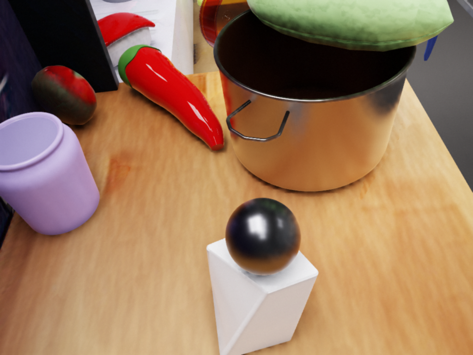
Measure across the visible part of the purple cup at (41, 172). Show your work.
Real size: about 6.5 cm
Edges: (18, 115), (65, 232)
Size in the image = sqrt((65 - 18)^2 + (232 - 115)^2) = 126 px
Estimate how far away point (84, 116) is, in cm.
27.1
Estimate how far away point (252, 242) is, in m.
0.13
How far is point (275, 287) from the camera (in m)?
0.15
